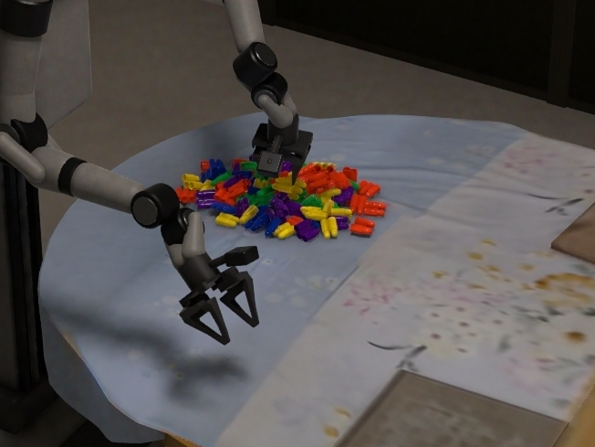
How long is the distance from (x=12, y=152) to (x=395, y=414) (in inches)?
30.11

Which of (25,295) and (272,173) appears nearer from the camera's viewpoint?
(272,173)

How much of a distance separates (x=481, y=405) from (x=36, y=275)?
103.3 centimetres

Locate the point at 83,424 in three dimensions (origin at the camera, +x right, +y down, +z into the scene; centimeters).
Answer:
(-42.9, 40.2, 406.7)

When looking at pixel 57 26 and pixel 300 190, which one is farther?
pixel 300 190

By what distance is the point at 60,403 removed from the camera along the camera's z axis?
4.13m

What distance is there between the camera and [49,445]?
402.1cm

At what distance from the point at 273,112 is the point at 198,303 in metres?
0.56

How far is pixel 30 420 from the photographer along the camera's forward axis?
160.22 inches

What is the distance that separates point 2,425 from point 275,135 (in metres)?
0.85

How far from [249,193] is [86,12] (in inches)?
19.30

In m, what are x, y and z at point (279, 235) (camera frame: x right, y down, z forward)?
(-0.033, 0.022, 3.749)

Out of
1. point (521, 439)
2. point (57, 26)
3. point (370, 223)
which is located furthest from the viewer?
point (370, 223)

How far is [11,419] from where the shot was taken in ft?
13.20

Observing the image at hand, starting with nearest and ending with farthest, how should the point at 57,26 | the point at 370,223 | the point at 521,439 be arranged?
the point at 521,439, the point at 57,26, the point at 370,223

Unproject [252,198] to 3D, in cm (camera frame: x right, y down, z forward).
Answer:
(-8.5, -4.7, 384.2)

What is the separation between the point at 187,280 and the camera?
3.28 metres

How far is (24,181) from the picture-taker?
380.2 centimetres

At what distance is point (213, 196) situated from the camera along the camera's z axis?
3.85 m

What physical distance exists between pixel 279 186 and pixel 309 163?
0.17 m

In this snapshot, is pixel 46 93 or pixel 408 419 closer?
pixel 408 419

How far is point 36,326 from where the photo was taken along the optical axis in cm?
401.9

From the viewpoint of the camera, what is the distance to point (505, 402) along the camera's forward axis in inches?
131.75
